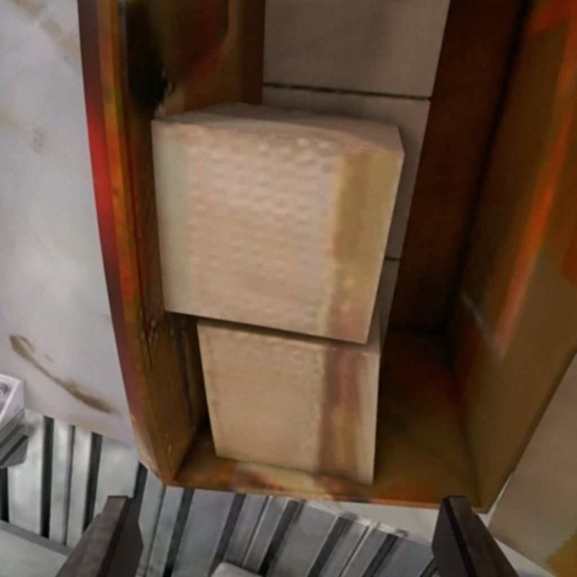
[request] Is the camera closer to the wooden block at (252, 191) than to point (509, 195)? (yes/no)
[reply] Yes
[request] Find the depth of point (393, 435). Use a full sentence.
[reply] In this image, the depth of point (393, 435) is roughly 190 mm.
[request] Between point (125, 283) and point (278, 513), which is nearer the lens? Use a full sentence.
[reply] Point (278, 513) and point (125, 283) differ in depth, and the closer of them is point (125, 283).
[request] Looking at this photo, what's the depth of point (178, 404)? Use a full sentence.
[reply] Measured from the camera, point (178, 404) is 164 mm away.
[request] Tell me the distance between the camera and point (386, 229). Use a full sentence.
[reply] The depth at point (386, 229) is 124 mm.
[request] how far away is point (178, 404) from point (393, 435)
Use a full sentence.
[reply] The segment joining point (393, 435) and point (178, 404) has a length of 87 mm.
[request] How far from the camera would you say point (383, 191) is? Use a full sentence.
[reply] In camera coordinates, point (383, 191) has a depth of 120 mm.
[request] Measure the straight-line distance from the wooden block at (252, 191) to point (386, 229). Use a full sentence.
[reply] The real-world distance between the wooden block at (252, 191) and point (386, 229) is approximately 37 mm.
